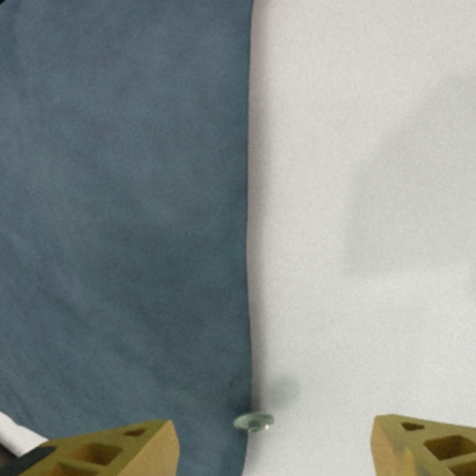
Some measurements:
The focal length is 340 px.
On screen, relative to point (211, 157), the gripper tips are lower.
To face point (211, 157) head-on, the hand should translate 2cm left and 7cm up.
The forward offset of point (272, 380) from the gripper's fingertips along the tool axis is 6cm.
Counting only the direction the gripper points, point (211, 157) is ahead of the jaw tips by 5cm.
